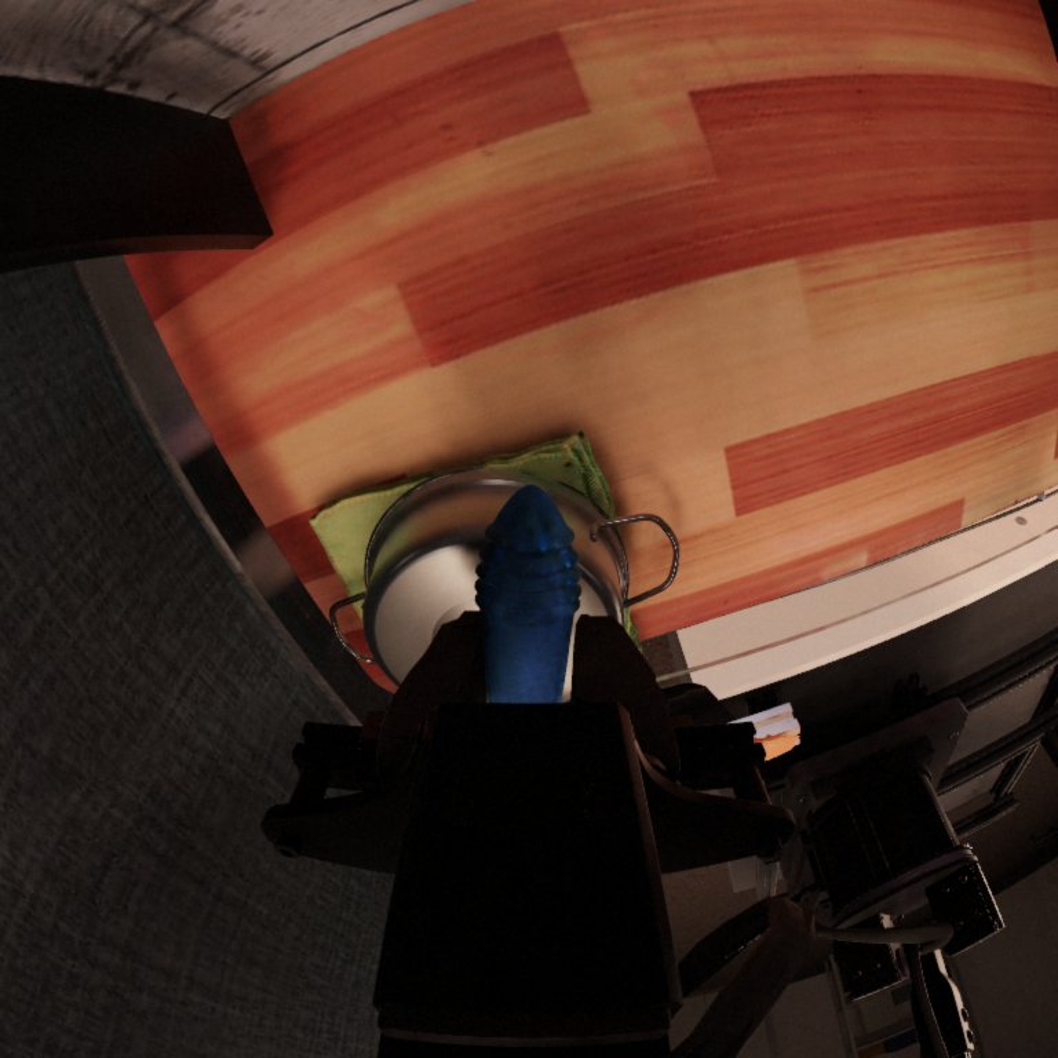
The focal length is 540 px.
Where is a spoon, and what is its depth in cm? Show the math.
Pixel: (539, 587)
Edge pixels: (476, 593), (581, 593)
Span in the image = 581 - 476 = 105 px
Real span ≈ 2.5 cm
Distance from the camera = focal length × real span / span in the image = 540 × 2.5 / 105 = 12.9 cm
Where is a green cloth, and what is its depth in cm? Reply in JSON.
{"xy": [340, 520], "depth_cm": 18.2}
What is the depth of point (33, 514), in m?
0.122
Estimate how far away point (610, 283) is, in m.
0.151
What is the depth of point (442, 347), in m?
0.161
